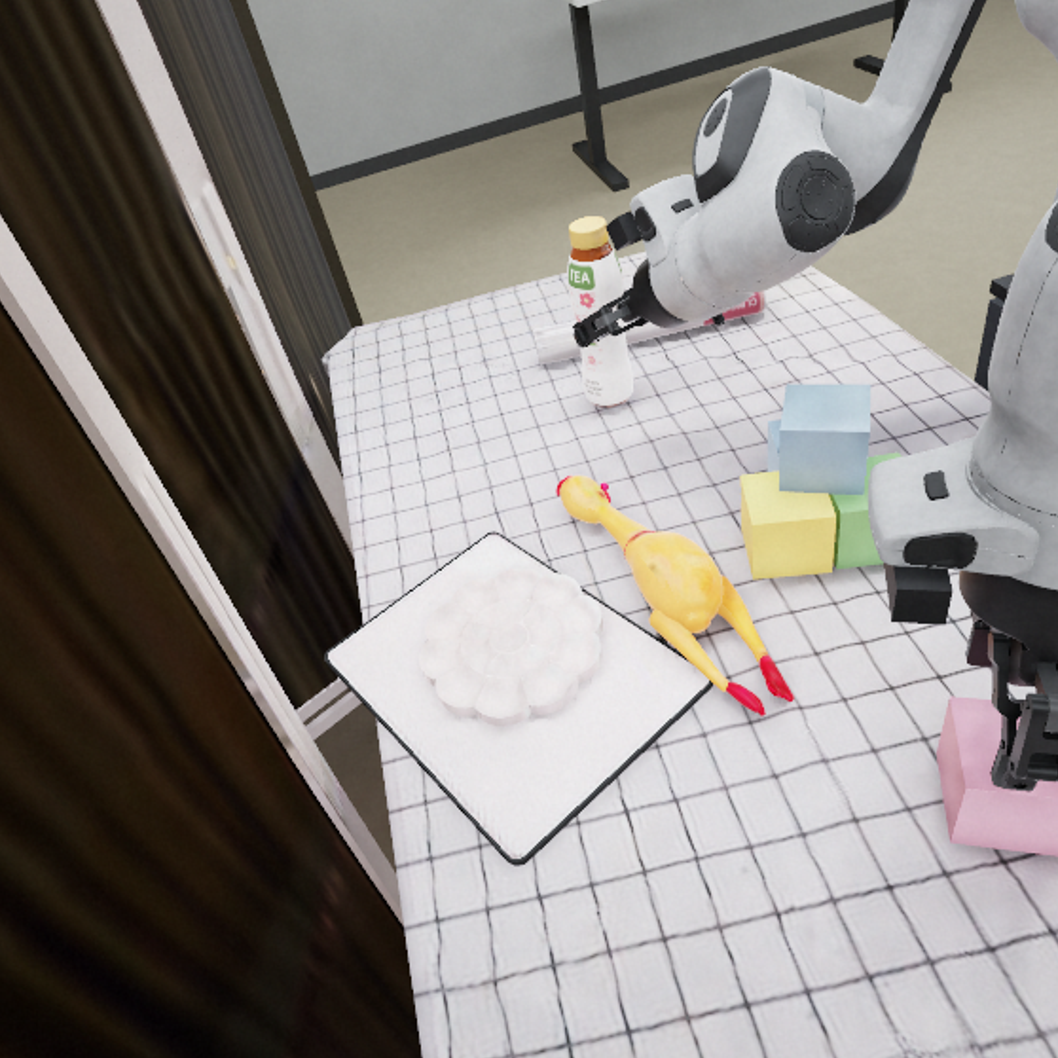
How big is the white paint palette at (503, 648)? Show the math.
Actual size ≈ 17.5 cm
Edges: (423, 674), (602, 618)
Apparent size = √((602 − 423)² + (674 − 618)²) = 188 px
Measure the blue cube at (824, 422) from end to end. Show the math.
Actual size ≈ 9.7 cm
Edges: (824, 384), (824, 492)
Apparent size = 492 − 384 = 108 px
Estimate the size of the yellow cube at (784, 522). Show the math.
Actual size ≈ 9.0 cm
Edges: (741, 527), (835, 518)
Apparent size = √((835 − 741)² + (527 − 518)²) = 94 px
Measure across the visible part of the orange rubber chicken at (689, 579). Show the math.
Actual size ≈ 6.7 cm
Edges: (654, 608), (712, 561)
Apparent size = √((712 − 654)² + (608 − 561)²) = 75 px
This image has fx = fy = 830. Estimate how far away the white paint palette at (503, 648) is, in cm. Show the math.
Distance = focal length × actual size / apparent size = 830 × 17.5 / 188 = 77.3 cm
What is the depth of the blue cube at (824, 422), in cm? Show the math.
Distance = focal length × actual size / apparent size = 830 × 9.7 / 108 = 74.5 cm
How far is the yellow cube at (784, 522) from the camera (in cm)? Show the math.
Distance = focal length × actual size / apparent size = 830 × 9.0 / 94 = 79.5 cm
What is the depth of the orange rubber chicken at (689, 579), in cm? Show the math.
Distance = focal length × actual size / apparent size = 830 × 6.7 / 75 = 74.1 cm
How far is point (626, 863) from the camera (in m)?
0.61
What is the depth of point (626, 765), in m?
0.66
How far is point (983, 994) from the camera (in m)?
0.50
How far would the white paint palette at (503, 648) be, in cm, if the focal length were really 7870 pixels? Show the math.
Distance = focal length × actual size / apparent size = 7870 × 17.5 / 188 = 732.6 cm
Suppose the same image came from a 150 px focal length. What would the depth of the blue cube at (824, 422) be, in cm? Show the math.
Distance = focal length × actual size / apparent size = 150 × 9.7 / 108 = 13.5 cm
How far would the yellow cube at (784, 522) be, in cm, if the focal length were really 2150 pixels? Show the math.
Distance = focal length × actual size / apparent size = 2150 × 9.0 / 94 = 205.9 cm
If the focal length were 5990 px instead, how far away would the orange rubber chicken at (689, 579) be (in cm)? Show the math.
Distance = focal length × actual size / apparent size = 5990 × 6.7 / 75 = 535.1 cm
